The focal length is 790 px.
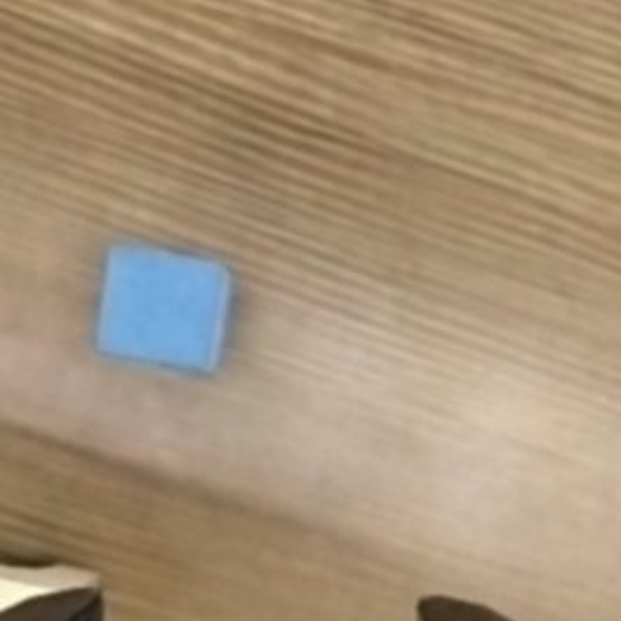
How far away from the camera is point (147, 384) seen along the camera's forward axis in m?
0.254

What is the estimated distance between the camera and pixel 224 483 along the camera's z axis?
0.252 m

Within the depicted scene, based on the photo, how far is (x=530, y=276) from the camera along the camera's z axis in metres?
0.258

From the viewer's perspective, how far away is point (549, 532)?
0.825ft

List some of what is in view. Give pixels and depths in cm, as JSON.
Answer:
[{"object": "blue cube", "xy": [154, 311], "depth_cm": 20.2}]

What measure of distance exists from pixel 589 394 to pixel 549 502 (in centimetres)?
3.7

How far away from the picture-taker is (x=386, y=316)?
0.257 m

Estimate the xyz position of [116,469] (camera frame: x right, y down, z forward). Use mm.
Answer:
(-63, 53, 252)

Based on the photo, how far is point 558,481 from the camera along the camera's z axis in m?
0.253

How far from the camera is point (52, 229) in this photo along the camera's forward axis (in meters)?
0.258

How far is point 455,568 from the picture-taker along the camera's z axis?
0.250 m

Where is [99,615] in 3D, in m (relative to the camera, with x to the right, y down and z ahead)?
(-0.034, 0.049, 0.120)
